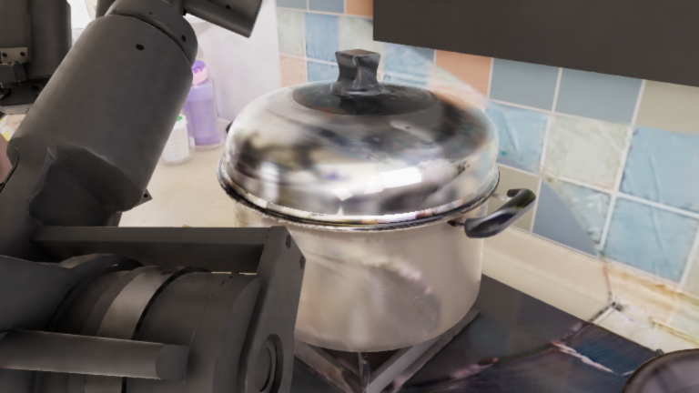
Operator: i need the depth for the spot at pixel (308, 319)
Tell me briefly.
Robot: The spot at pixel (308, 319) sits about 0.478 meters away.
Operator: Checking: how far is the big steel pot seen at (363, 269) from my camera right now? Tell me briefly.
Robot: Roughly 0.438 meters from the viewpoint.
Operator: Compute the norm of the vector from the big steel pot seen at (363, 269) to the spot at pixel (126, 107). Tell me briefly.
Robot: Somewhere around 0.256 meters.
Operator: Need to know the nearer one: the spot at pixel (267, 330) or the steel pot lid seen at (436, 166). Tell me briefly.
Robot: The spot at pixel (267, 330) is closest.
Operator: Distance, the spot at pixel (267, 330) to the steel pot lid seen at (436, 166)? Tell me briefly.
Robot: Looks like 0.273 meters.
Operator: The spot at pixel (293, 204) — depth? Tell me briefly.
Robot: Estimated at 0.418 meters.
Operator: Looking at this photo, is the spot at pixel (126, 107) farther from the camera than the spot at pixel (417, 228)? Answer yes or no.
Robot: No.
